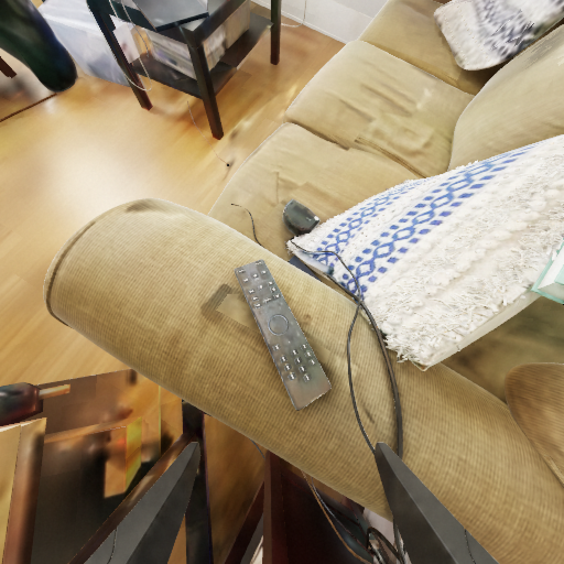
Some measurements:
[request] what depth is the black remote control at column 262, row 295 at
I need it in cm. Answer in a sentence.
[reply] The black remote control at column 262, row 295 sits about 23.8 cm away.
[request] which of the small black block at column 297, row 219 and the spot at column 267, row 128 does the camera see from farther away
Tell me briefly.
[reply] It would be the spot at column 267, row 128.
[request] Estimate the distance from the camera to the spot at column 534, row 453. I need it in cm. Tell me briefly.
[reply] 22.4 cm.
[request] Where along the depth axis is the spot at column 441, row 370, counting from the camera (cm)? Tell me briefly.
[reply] That's 26.9 cm.
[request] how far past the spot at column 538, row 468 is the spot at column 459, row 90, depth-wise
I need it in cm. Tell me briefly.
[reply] The spot at column 459, row 90 is farther by 54.8 cm.
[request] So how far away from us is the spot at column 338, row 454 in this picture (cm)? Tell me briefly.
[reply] 22.3 cm or so.
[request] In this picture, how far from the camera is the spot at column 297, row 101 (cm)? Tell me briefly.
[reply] About 65.1 cm.
